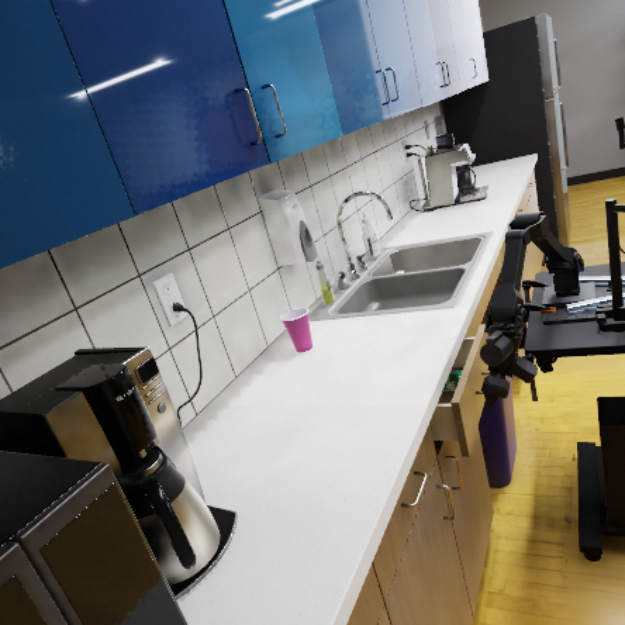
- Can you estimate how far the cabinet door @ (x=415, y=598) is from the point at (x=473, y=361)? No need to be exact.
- approx. 0.6 m
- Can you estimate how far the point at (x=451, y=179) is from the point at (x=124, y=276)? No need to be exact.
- approx. 2.2 m
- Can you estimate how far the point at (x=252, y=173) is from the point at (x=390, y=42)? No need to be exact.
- approx. 0.7 m
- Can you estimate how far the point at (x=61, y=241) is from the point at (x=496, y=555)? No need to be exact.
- approx. 1.7 m
